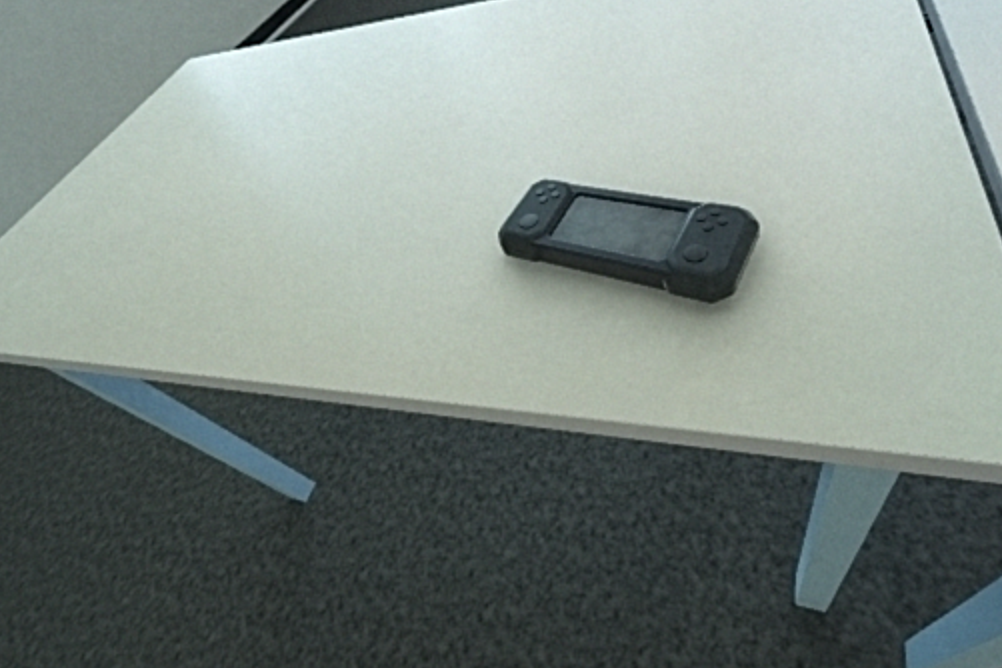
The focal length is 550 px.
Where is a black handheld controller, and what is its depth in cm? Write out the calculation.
Pixel: (657, 243)
Opposite edges: (516, 207), (749, 261)
Span in the image = √((749 − 516)² + (261 − 207)²) = 239 px
Actual span ≈ 19.8 cm
Distance from the camera = focal length × actual span ÷ span in the image = 550 × 19.8 ÷ 239 = 45.6 cm
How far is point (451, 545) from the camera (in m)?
1.109
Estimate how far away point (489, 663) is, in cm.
96.1
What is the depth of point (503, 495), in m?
1.143
